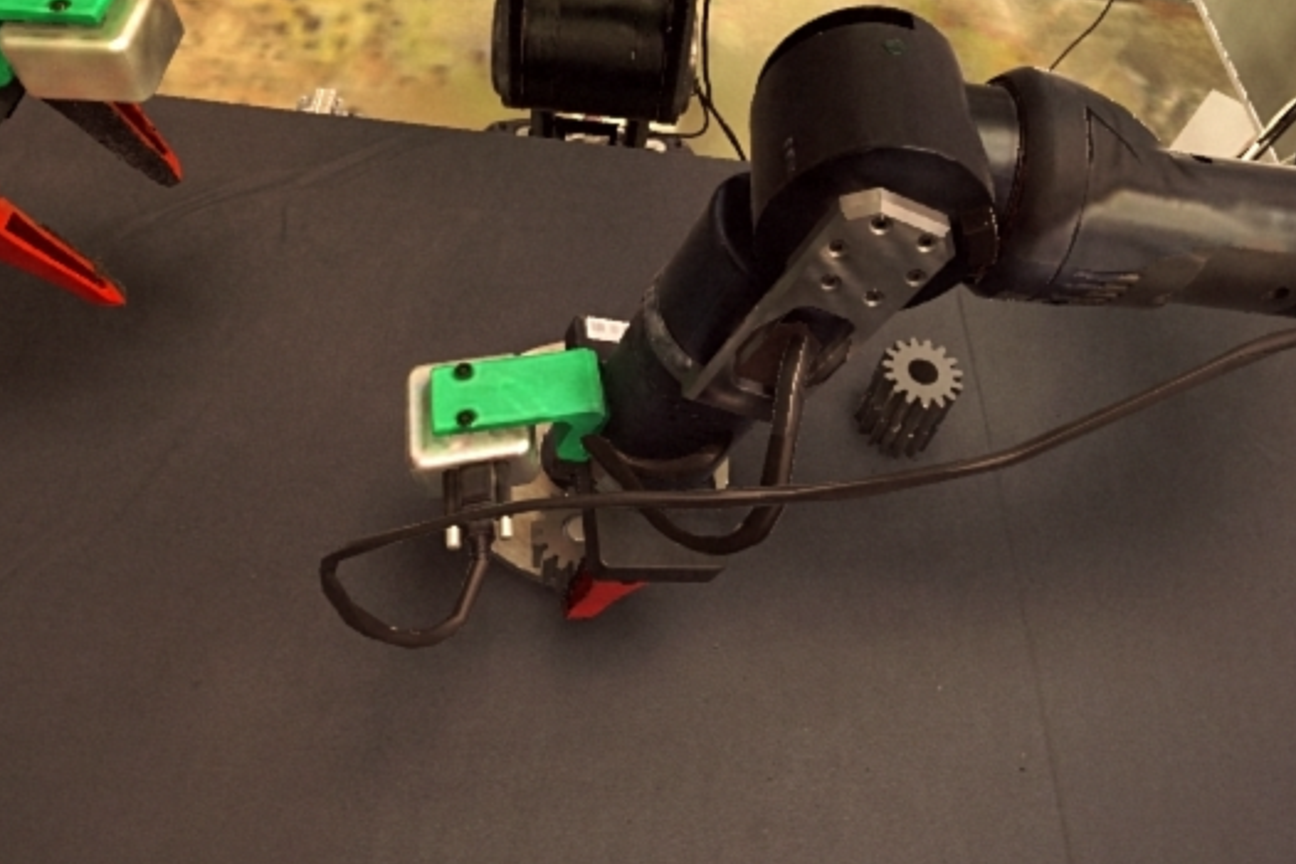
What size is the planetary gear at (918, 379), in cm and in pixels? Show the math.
Real size: about 4.4 cm
Opposite edges: (893, 429), (933, 350)
Size in the image = sqrt((933 - 893)^2 + (429 - 350)^2) = 89 px
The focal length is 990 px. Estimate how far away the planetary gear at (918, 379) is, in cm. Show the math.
Distance from the camera = focal length * real size / size in the image = 990 * 4.4 / 89 = 48.9 cm
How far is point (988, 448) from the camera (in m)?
0.53
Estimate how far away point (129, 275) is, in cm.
51.8
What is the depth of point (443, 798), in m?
0.40
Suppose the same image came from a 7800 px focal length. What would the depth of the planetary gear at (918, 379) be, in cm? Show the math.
Distance from the camera = focal length * real size / size in the image = 7800 * 4.4 / 89 = 385.6 cm
